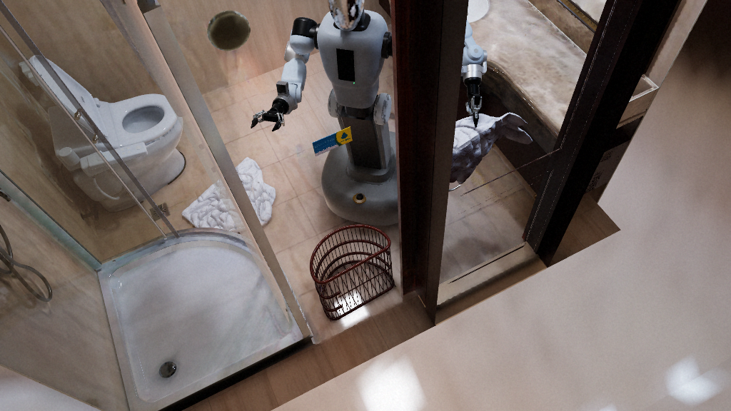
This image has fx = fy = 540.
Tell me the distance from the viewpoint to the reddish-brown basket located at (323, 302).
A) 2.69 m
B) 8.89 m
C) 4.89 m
A
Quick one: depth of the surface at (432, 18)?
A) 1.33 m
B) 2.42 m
A
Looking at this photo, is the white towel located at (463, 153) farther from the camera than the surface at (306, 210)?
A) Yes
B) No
B
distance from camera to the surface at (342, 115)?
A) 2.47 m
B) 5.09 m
A
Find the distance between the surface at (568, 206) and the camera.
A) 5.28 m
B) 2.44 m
B
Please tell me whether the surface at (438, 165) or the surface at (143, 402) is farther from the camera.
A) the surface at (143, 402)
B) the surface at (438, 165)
A
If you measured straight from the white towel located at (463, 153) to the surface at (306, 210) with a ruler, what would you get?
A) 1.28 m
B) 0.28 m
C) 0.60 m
A
